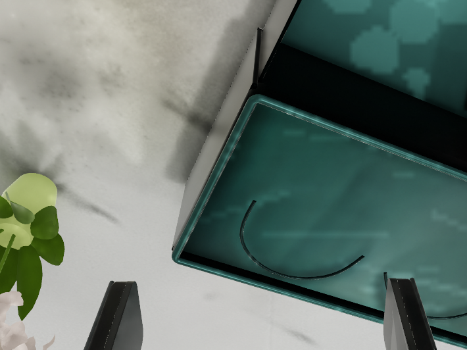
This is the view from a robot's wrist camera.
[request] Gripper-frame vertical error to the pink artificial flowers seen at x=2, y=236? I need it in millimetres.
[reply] 119 mm down
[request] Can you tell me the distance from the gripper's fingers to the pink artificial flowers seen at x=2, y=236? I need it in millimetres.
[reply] 293 mm
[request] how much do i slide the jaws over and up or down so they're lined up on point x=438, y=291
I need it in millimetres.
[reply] 114 mm to the right / 150 mm down
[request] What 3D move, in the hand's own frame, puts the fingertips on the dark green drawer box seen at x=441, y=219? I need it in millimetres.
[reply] 105 mm to the right / 83 mm down / 162 mm forward
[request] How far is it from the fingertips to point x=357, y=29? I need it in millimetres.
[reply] 215 mm
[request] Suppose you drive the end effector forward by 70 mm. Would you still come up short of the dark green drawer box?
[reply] Yes
